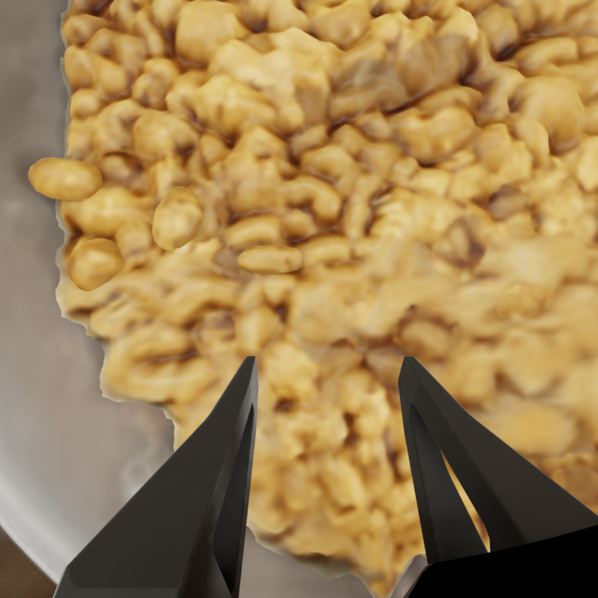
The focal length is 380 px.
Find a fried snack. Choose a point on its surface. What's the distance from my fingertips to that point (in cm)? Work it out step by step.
Where the fingertips would meet: at (329, 367), depth ≈ 13.1 cm
Fried snack: at (251, 261), depth ≈ 20.0 cm
Forward = object depth - fingertip depth = 20.0 - 13.1 = 6.9 cm
Right of the fingertips ≈ -3.5 cm
Down from the fingertips ≈ -4.3 cm
Distance = √(forward² + right² + down²) = √(6.9² + (-3.5)² + (-4.3)²) = 8.9 cm
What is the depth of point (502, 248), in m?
0.210
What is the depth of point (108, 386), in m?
0.197
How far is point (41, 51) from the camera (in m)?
0.219
